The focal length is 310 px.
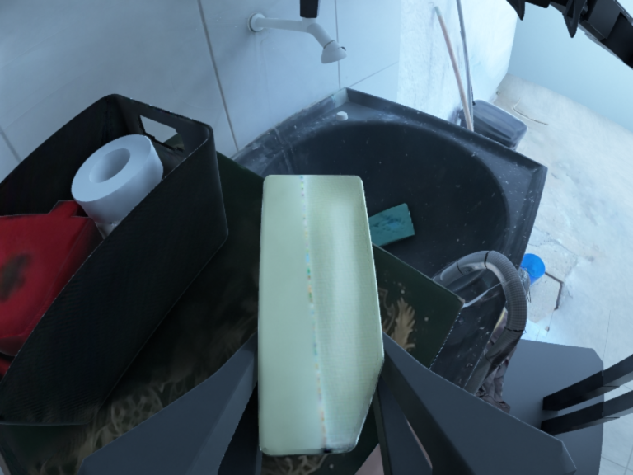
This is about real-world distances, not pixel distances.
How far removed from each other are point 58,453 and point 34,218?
0.119 metres

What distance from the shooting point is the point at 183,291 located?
140 mm

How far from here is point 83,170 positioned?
0.126 meters

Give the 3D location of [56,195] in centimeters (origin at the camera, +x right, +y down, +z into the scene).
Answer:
(-15.2, -2.5, 13.4)

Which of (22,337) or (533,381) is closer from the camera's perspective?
(22,337)

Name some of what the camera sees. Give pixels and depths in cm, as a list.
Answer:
- pale green soap bar [316, 281]: 9.3 cm
- broom [439, 17]: 90.9 cm
- white tap [308, 19]: 36.5 cm
- grey hose [483, 372]: 32.9 cm

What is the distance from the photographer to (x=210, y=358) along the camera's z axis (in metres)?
0.127

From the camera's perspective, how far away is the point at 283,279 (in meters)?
0.093

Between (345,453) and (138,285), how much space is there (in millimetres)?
107

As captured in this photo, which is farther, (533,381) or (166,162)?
(533,381)

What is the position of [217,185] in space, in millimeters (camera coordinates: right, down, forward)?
(-43, -22, 128)

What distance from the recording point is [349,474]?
99 millimetres

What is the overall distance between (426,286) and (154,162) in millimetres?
148

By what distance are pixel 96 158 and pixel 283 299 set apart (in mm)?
130

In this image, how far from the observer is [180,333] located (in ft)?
0.434

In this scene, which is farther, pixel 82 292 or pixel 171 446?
pixel 82 292

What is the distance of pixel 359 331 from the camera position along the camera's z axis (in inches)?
3.26

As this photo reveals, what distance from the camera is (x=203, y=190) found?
119 millimetres
